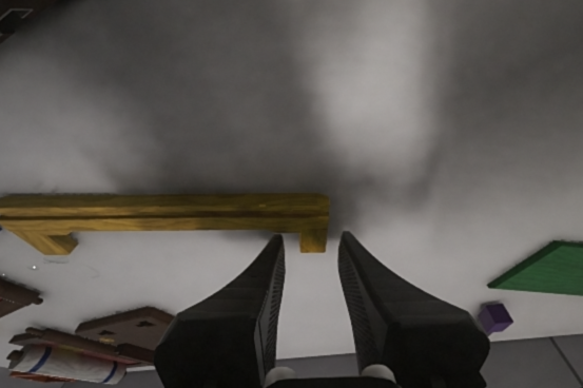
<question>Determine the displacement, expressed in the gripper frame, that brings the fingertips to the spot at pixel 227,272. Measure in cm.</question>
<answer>left by 6.0, then down by 4.2, then forward by 2.8</answer>
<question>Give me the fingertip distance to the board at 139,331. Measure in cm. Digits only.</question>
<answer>21.9</answer>
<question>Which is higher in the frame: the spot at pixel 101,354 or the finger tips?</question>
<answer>the finger tips</answer>
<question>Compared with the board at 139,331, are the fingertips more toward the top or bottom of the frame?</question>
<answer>top</answer>
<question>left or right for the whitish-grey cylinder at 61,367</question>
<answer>left</answer>
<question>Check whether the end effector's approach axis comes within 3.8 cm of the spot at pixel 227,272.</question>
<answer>nope</answer>
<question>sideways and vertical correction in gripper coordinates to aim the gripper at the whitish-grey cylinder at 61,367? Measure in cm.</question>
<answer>left by 28.7, then down by 20.9</answer>
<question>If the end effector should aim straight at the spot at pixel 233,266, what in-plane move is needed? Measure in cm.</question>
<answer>left by 5.4, then down by 3.3</answer>
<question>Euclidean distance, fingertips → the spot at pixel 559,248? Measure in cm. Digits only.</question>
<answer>15.1</answer>
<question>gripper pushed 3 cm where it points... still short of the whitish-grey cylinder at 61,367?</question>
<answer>yep</answer>
